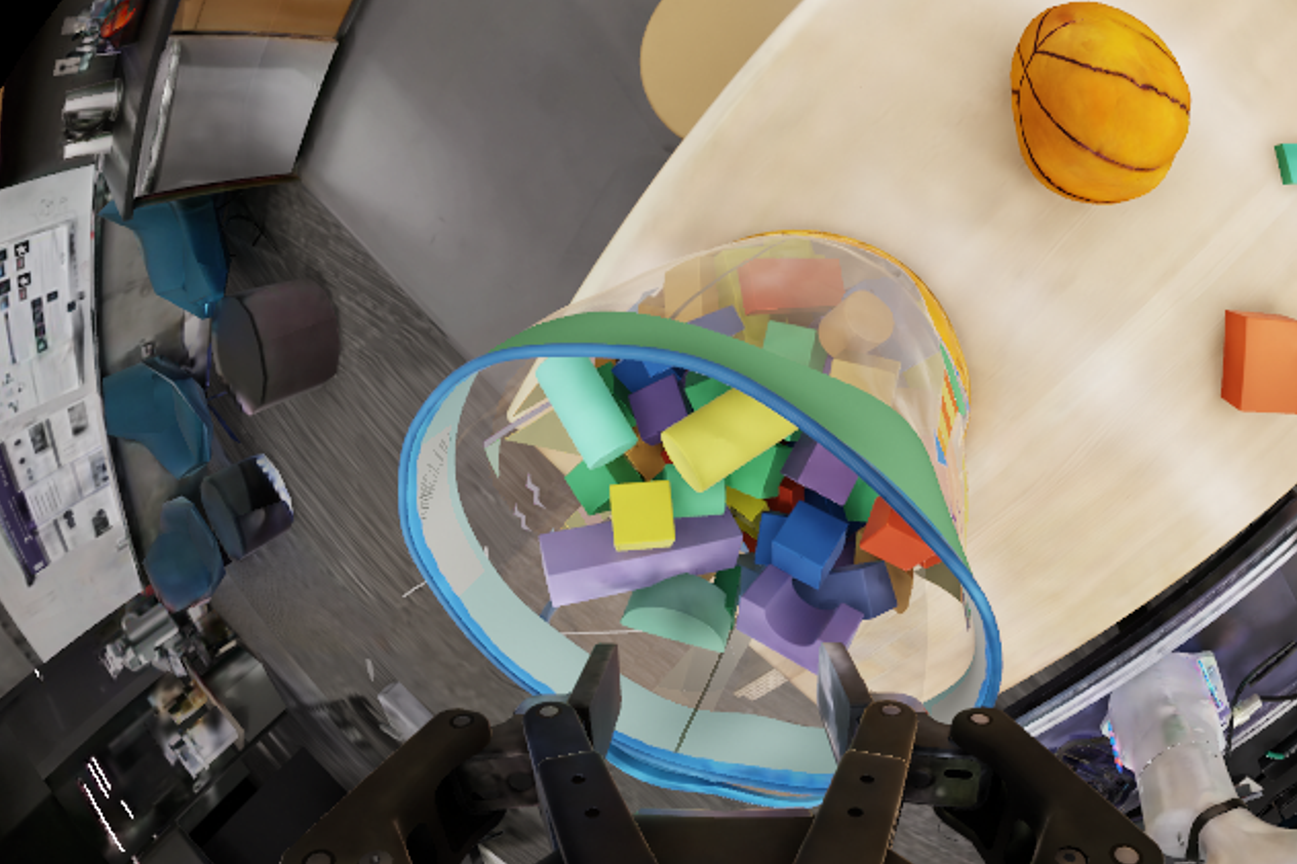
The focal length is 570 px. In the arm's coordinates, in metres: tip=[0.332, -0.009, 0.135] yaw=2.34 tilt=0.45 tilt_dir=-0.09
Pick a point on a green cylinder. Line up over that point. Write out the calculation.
Green cylinder: at (590, 419)
Spot straight below the gripper: (842, 422)
Error right in the picture ≈ -0.142 m
Error up in the picture ≈ 0.007 m
Picture right, in the arm's axes = (cos(yaw), sin(yaw)) = (cos(2.34), sin(2.34)) = (-0.696, 0.718)
Picture up, in the arm's axes = (-sin(yaw), cos(yaw)) = (-0.718, -0.696)
Move = error right * picture right + error up * picture up = -0.142 * (-0.696, 0.718) + 0.007 * (-0.718, -0.696) = (0.094, -0.107) m
New position = tip + move = (0.332, -0.009) + (0.094, -0.107) = (0.426, -0.116) m
Distance to move = sqrt(0.094^2 + (-0.107)^2) = 0.142 m
Already lined up (within 0.02 m)? 0.142 >= 0.02, so no
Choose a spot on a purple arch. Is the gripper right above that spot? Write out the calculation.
Purple arch: at (766, 598)
Spot straight below the gripper: (842, 422)
Error right in the picture ≈ -0.029 m
Error up in the picture ≈ -0.101 m
Picture right, in the arm's axes = (cos(yaw), sin(yaw)) = (cos(2.34), sin(2.34)) = (-0.696, 0.718)
Picture up, in the arm's axes = (-sin(yaw), cos(yaw)) = (-0.718, -0.696)
Move = error right * picture right + error up * picture up = -0.029 * (-0.696, 0.718) + (-0.101) * (-0.718, -0.696) = (0.093, 0.049) m
New position = tip + move = (0.332, -0.009) + (0.093, 0.049) = (0.425, 0.040) m
Distance to move = sqrt(0.093^2 + 0.049^2) = 0.105 m
Lined up (within 0.02 m)? 0.105 >= 0.02, so no
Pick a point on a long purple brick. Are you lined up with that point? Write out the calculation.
Long purple brick: at (575, 551)
Spot straight below the gripper: (842, 422)
Error right in the picture ≈ -0.147 m
Error up in the picture ≈ -0.073 m
Picture right, in the arm's axes = (cos(yaw), sin(yaw)) = (cos(2.34), sin(2.34)) = (-0.696, 0.718)
Picture up, in the arm's axes = (-sin(yaw), cos(yaw)) = (-0.718, -0.696)
Move = error right * picture right + error up * picture up = -0.147 * (-0.696, 0.718) + (-0.073) * (-0.718, -0.696) = (0.155, -0.055) m
New position = tip + move = (0.332, -0.009) + (0.155, -0.055) = (0.487, -0.064) m
Distance to move = sqrt(0.155^2 + (-0.055)^2) = 0.164 m
Lined up (within 0.02 m)? 0.164 >= 0.02, so no
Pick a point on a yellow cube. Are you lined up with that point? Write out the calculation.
Yellow cube: at (639, 522)
Spot straight below the gripper: (842, 422)
Error right in the picture ≈ -0.101 m
Error up in the picture ≈ -0.045 m
Picture right, in the arm's axes = (cos(yaw), sin(yaw)) = (cos(2.34), sin(2.34)) = (-0.696, 0.718)
Picture up, in the arm's axes = (-sin(yaw), cos(yaw)) = (-0.718, -0.696)
Move = error right * picture right + error up * picture up = -0.101 * (-0.696, 0.718) + (-0.045) * (-0.718, -0.696) = (0.103, -0.041) m
New position = tip + move = (0.332, -0.009) + (0.103, -0.041) = (0.435, -0.050) m
Distance to move = sqrt(0.103^2 + (-0.041)^2) = 0.111 m
Lined up (within 0.02 m)? 0.111 >= 0.02, so no
